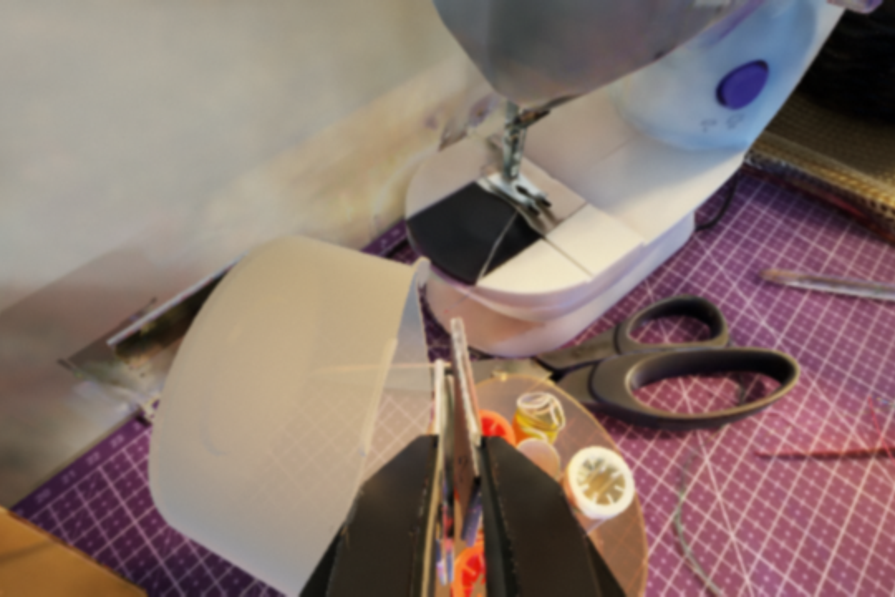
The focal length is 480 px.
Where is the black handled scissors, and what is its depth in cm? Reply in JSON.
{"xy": [595, 370], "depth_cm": 20.6}
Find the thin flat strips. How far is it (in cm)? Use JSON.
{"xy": [471, 513], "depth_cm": 9.0}
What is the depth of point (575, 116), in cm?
23.7
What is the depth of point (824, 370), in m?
0.221
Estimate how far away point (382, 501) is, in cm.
5.4
